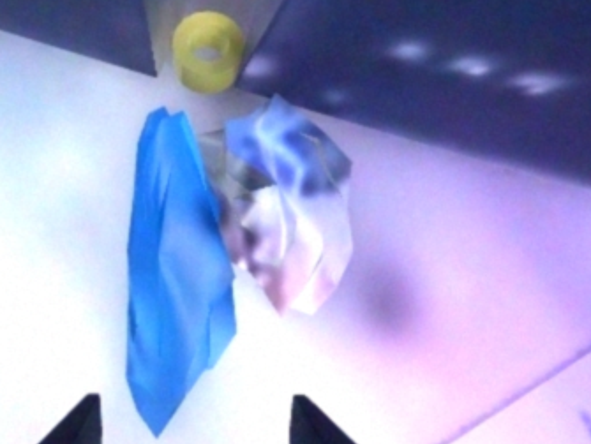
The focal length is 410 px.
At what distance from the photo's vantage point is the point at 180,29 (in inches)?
4.83

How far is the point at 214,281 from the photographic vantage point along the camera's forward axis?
0.12 metres

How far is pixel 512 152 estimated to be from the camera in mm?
151

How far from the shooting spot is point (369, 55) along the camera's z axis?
11.1 centimetres

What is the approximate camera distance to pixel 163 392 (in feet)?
0.38

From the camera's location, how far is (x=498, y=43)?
104mm

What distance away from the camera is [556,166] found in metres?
0.15

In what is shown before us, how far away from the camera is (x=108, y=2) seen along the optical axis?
0.303ft

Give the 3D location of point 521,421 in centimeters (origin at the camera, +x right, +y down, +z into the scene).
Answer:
(5.8, 5.6, 15.0)

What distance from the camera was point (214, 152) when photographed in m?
0.13
